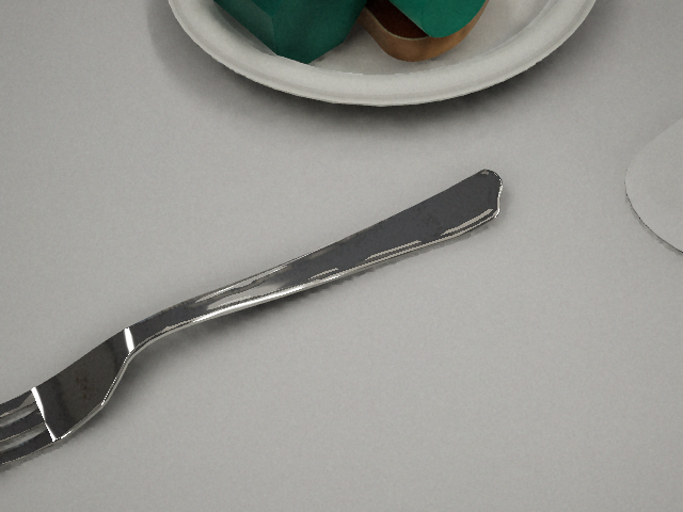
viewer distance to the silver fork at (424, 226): 26.7 cm
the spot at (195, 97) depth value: 30.3 cm
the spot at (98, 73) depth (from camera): 31.1 cm
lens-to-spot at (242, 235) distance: 27.0 cm
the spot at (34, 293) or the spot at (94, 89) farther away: the spot at (94, 89)
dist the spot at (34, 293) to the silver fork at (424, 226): 11.2 cm
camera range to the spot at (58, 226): 27.4 cm
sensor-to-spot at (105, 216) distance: 27.6 cm
